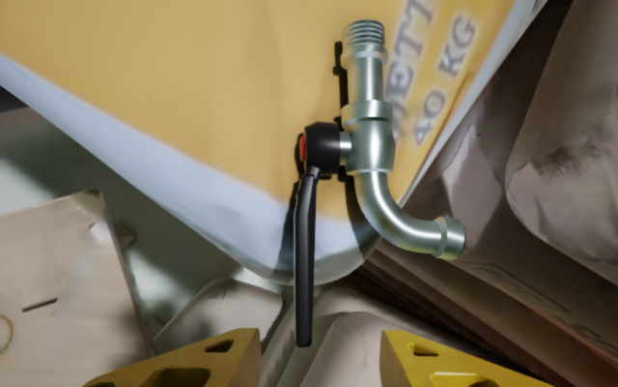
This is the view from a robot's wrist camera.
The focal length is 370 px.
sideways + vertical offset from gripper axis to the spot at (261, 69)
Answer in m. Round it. left by 0.02 m, up by 0.06 m
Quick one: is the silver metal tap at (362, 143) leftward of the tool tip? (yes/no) no
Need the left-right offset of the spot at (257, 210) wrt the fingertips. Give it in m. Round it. left by 0.02 m
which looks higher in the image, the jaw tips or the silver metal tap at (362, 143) the silver metal tap at (362, 143)
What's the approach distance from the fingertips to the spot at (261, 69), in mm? 77 mm
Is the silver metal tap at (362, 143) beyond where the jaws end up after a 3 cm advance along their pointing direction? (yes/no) yes
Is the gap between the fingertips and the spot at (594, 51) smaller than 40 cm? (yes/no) yes
